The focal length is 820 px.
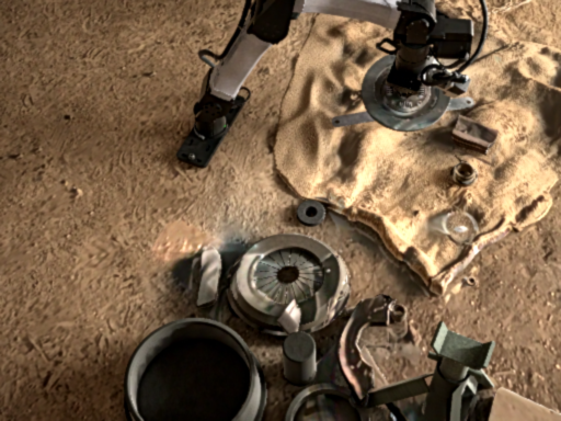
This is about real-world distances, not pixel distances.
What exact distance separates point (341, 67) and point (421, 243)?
0.468 m

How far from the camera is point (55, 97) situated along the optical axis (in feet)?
6.014

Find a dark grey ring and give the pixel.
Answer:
(319, 209)

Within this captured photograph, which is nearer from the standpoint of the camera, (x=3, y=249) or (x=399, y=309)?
(x=399, y=309)

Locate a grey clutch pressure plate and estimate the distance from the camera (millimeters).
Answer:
[324, 264], 1529 millimeters

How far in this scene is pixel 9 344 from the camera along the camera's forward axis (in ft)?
4.967

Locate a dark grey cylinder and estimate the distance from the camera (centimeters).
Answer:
(304, 375), 140.7 centimeters

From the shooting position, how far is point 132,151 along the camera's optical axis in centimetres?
173.3

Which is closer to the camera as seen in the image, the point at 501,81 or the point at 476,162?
the point at 476,162

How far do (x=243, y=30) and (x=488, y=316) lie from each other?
0.686 metres

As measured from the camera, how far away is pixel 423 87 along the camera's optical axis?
5.382 ft

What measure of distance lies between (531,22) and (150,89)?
35.03 inches

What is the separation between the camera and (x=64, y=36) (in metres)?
1.940

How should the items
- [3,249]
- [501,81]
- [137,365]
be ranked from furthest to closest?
[501,81] → [3,249] → [137,365]

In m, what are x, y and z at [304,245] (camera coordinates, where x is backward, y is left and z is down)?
(-1.562, -0.045, 0.066)

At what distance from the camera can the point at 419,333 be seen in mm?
1495

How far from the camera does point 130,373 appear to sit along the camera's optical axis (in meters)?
1.389

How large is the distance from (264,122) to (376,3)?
452mm

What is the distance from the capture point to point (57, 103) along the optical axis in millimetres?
1822

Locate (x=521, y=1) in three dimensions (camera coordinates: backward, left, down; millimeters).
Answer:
(-1932, -566, -491)
